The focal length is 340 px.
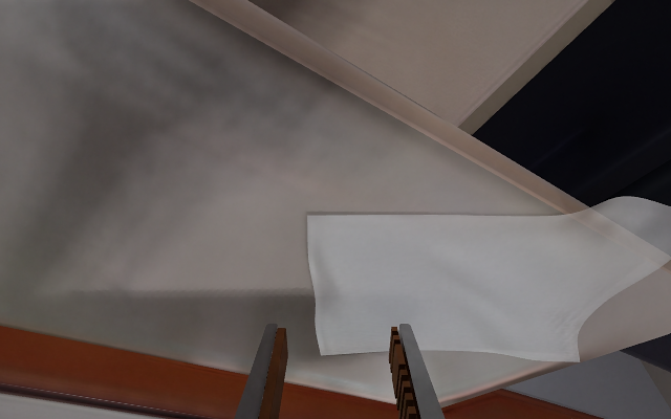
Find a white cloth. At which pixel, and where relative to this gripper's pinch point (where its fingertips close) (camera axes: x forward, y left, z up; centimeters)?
[380,269], offset (-1.4, -1.3, 2.9)

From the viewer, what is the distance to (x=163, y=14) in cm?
6.5

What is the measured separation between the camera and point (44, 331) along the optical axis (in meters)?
0.16

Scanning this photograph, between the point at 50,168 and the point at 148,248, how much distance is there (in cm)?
3.6

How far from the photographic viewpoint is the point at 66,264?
0.12 metres

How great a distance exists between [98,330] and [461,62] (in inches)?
12.17

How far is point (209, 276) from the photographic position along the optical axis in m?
0.13

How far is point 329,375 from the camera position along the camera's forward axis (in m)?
0.20

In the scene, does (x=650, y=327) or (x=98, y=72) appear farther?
(x=650, y=327)

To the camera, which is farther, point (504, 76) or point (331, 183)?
point (504, 76)

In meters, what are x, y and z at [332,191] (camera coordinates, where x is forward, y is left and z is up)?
(0.097, 0.001, 0.005)

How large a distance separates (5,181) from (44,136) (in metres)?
0.02

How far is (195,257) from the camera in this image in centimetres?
11.9

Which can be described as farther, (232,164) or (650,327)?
(650,327)

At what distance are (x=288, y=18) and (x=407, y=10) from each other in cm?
9.1

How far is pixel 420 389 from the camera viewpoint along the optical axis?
99mm

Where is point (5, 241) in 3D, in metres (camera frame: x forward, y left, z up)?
(0.112, 0.108, -0.010)

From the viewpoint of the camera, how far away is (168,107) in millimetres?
79
